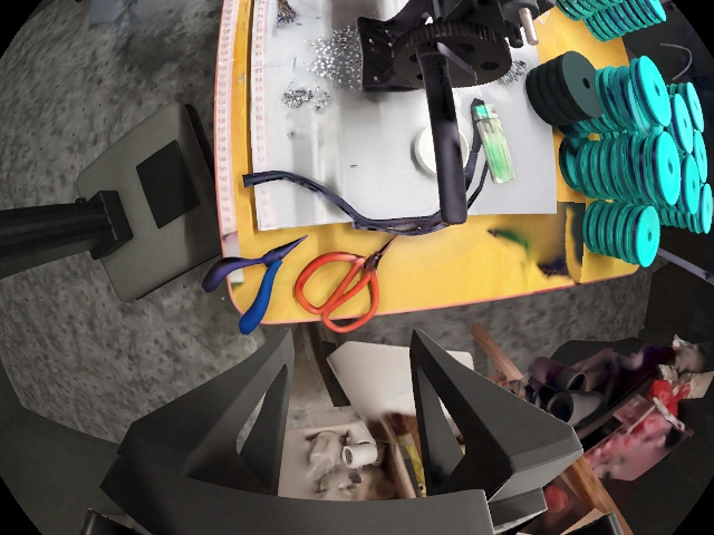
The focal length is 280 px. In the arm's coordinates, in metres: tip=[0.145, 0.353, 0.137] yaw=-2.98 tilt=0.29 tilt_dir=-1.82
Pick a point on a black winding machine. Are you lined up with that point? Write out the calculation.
Black winding machine: pixel (446, 61)
Spot straight below the gripper: (333, 261)
Error right in the image ~ 0.055 m
Error up in the image ~ 0.137 m
Image right, in the arm's axes = (cos(yaw), sin(yaw)) = (cos(-2.98), sin(-2.98)) = (-0.987, -0.161)
Image up, in the arm's axes = (-sin(yaw), cos(yaw)) = (0.161, -0.987)
Move = error right * image right + error up * image up = 0.055 * (-0.987, -0.161) + 0.137 * (0.161, -0.987) = (-0.032, -0.144) m
New position = tip + move = (0.145, 0.353) + (-0.032, -0.144) = (0.113, 0.209) m
Distance to move = sqrt((-0.032)**2 + (-0.144)**2) = 0.148 m
Lined up (within 0.02 m)? 0.148 >= 0.02, so no
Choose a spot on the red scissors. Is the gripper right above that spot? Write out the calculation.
Red scissors: pixel (338, 301)
Spot straight below the gripper: (333, 261)
Error right in the image ~ 0.005 m
Error up in the image ~ -0.041 m
Image right, in the arm's axes = (cos(yaw), sin(yaw)) = (cos(-2.98), sin(-2.98)) = (-0.987, -0.161)
Image up, in the arm's axes = (-sin(yaw), cos(yaw)) = (0.161, -0.987)
Move = error right * image right + error up * image up = 0.005 * (-0.987, -0.161) + (-0.041) * (0.161, -0.987) = (-0.012, 0.040) m
New position = tip + move = (0.145, 0.353) + (-0.012, 0.040) = (0.133, 0.393) m
Distance to move = sqrt((-0.012)**2 + 0.040**2) = 0.042 m
Lined up (within 0.02 m)? 0.042 >= 0.02, so no
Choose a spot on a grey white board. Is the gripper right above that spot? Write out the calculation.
Grey white board: pixel (363, 128)
Spot straight below the gripper: (333, 261)
Error right in the image ~ 0.028 m
Error up in the image ~ 0.125 m
Image right, in the arm's axes = (cos(yaw), sin(yaw)) = (cos(-2.98), sin(-2.98)) = (-0.987, -0.161)
Image up, in the arm's axes = (-sin(yaw), cos(yaw)) = (0.161, -0.987)
Move = error right * image right + error up * image up = 0.028 * (-0.987, -0.161) + 0.125 * (0.161, -0.987) = (-0.008, -0.128) m
New position = tip + move = (0.145, 0.353) + (-0.008, -0.128) = (0.137, 0.225) m
Distance to move = sqrt((-0.008)**2 + (-0.128)**2) = 0.128 m
Lined up (within 0.02 m)? 0.128 >= 0.02, so no
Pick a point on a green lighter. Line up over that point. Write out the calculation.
Green lighter: pixel (488, 129)
Spot straight below the gripper: (333, 261)
Error right in the image ~ 0.152 m
Error up in the image ~ 0.135 m
Image right, in the arm's axes = (cos(yaw), sin(yaw)) = (cos(-2.98), sin(-2.98)) = (-0.987, -0.161)
Image up, in the arm's axes = (-sin(yaw), cos(yaw)) = (0.161, -0.987)
Move = error right * image right + error up * image up = 0.152 * (-0.987, -0.161) + 0.135 * (0.161, -0.987) = (-0.128, -0.158) m
New position = tip + move = (0.145, 0.353) + (-0.128, -0.158) = (0.017, 0.195) m
Distance to move = sqrt((-0.128)**2 + (-0.158)**2) = 0.203 m
Lined up before the move (within 0.02 m)? 0.203 >= 0.02, so no
